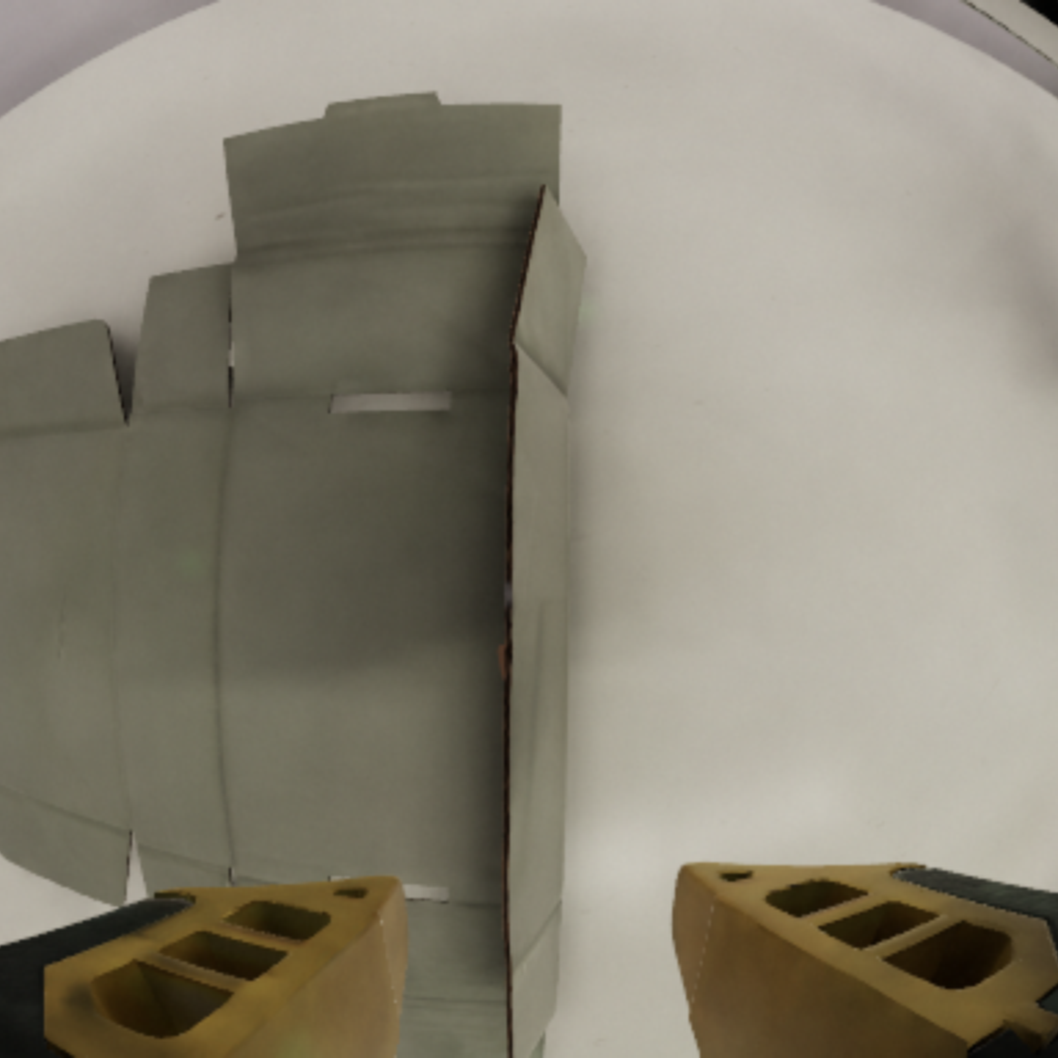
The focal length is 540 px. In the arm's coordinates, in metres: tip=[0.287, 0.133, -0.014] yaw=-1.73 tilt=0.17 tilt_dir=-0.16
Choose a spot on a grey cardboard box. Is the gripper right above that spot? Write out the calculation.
Grey cardboard box: pixel (106, 637)
Going straight down, the gripper lands at: (520, 826)
Error right in the picture ≈ -0.128 m
Error up in the picture ≈ 0.033 m
Picture right, in the arm's axes = (cos(yaw), sin(yaw)) = (cos(-1.73), sin(-1.73)) = (-0.159, -0.987)
Picture up, in the arm's axes = (-sin(yaw), cos(yaw)) = (0.987, -0.159)
Move = error right × picture right + error up × picture up = -0.128 × (-0.159, -0.987) + 0.033 × (0.987, -0.159) = (0.053, 0.121) m
Goal = tip + move = (0.287, 0.133) + (0.053, 0.121) = (0.340, 0.254) m
Length of the move = √(0.053² + 0.121²) = 0.132 m
Lined up (within 0.02 m)? 0.132 ≥ 0.02, so no
